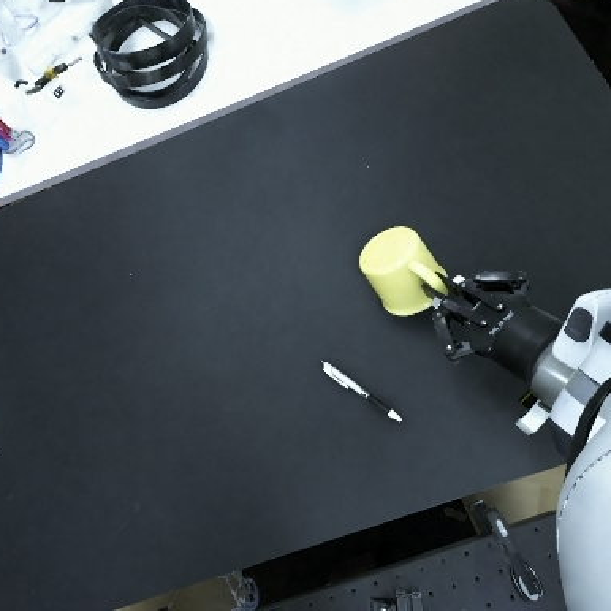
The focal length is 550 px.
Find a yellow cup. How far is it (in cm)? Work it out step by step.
Location: (406, 269)
Endpoints: (378, 234), (427, 308)
Size in pixels = √((427 − 378)² + (308 − 234)²) = 89 px
Actual size ≈ 12.0 cm
Depth = focal length × actual size ÷ size in pixels = 550 × 12.0 ÷ 89 = 74.2 cm
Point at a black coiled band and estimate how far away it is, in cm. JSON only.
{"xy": [171, 67], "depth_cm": 96.4}
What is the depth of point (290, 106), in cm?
93.8
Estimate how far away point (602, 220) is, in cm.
77.6
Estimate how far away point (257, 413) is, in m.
0.803
